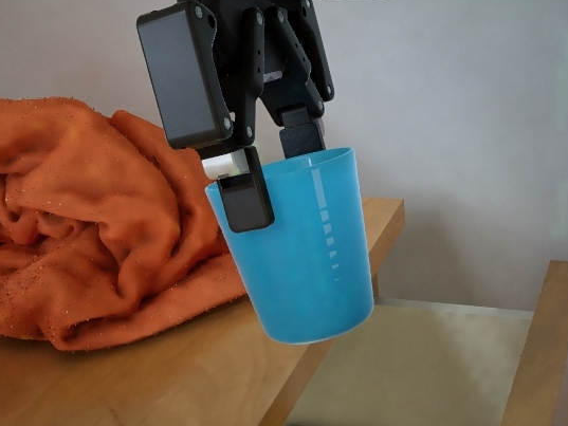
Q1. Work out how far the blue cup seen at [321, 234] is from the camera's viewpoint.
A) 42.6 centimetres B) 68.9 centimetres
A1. A

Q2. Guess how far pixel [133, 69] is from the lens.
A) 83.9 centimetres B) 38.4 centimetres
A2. A

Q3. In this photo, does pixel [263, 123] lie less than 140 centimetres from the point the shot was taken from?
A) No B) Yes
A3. B

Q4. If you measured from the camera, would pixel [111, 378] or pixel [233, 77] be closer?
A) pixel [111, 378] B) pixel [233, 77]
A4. B

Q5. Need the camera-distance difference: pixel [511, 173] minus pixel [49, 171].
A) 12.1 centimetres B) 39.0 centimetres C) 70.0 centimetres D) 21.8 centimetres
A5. A

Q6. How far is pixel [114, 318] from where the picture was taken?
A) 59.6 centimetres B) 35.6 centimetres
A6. A

